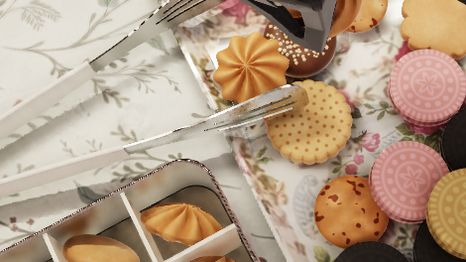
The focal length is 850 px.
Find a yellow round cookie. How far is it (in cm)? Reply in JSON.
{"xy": [314, 136], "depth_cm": 50.1}
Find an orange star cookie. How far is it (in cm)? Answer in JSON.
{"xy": [246, 71], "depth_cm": 50.5}
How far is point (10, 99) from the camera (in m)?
0.53
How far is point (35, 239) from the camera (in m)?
0.45
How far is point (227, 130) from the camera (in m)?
0.50
